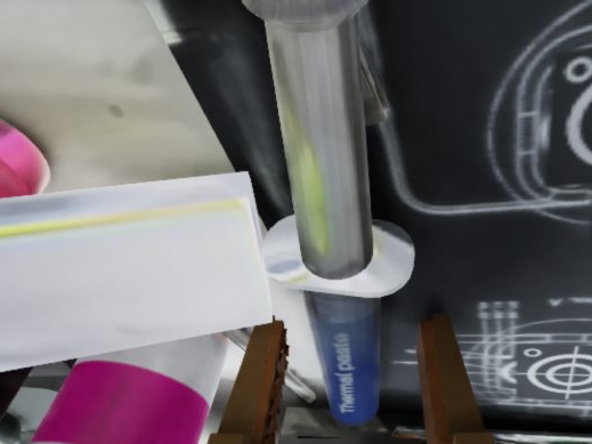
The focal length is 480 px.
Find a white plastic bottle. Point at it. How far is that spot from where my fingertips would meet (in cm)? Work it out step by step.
Where the fingertips would meet: at (353, 334), depth ≈ 12.4 cm
White plastic bottle: at (17, 312), depth ≈ 7.1 cm
Forward = object depth − fingertip depth = 7.1 − 12.4 = -5.3 cm
Right of the fingertips ≈ -4.9 cm
Down from the fingertips ≈ -1.0 cm
Distance = √(forward² + right² + down²) = √((-5.3)² + (-4.9)² + (-1.0)²) = 7.3 cm
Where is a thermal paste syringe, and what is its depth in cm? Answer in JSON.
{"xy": [337, 188], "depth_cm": 7.2}
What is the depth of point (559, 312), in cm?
11.6
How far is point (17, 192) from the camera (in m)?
0.099
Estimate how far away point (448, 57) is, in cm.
7.1
